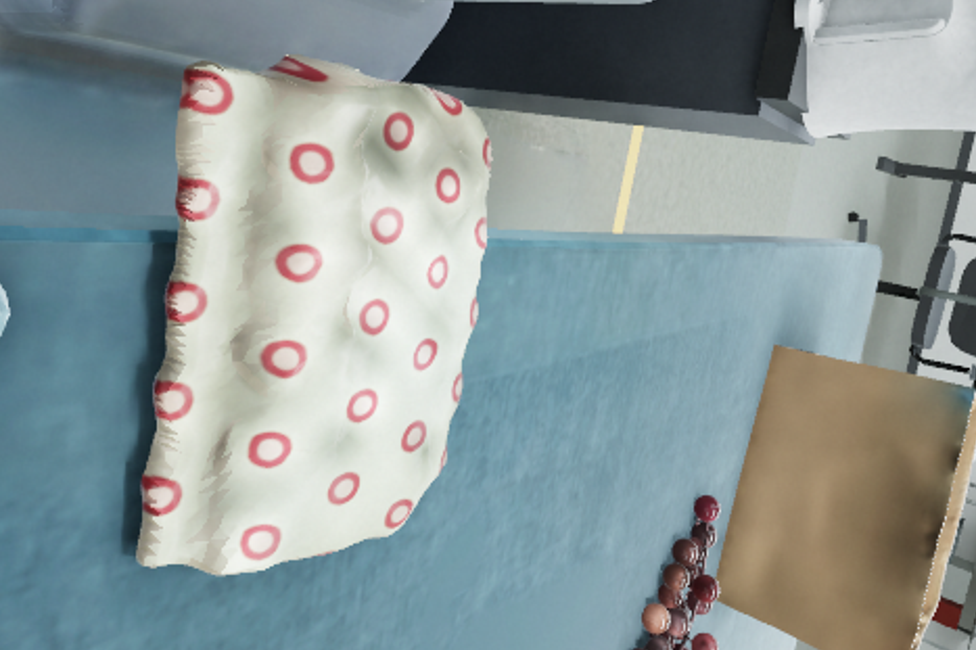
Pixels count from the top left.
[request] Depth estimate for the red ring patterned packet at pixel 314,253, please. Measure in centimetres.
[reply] 20.7 centimetres.
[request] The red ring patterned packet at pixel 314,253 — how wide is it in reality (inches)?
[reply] 3.7 inches.
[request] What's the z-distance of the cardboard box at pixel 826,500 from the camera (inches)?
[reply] 24.7 inches.
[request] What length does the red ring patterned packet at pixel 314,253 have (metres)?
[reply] 0.143 metres.
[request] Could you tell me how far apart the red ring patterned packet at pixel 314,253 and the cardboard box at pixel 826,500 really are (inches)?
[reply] 21.6 inches.
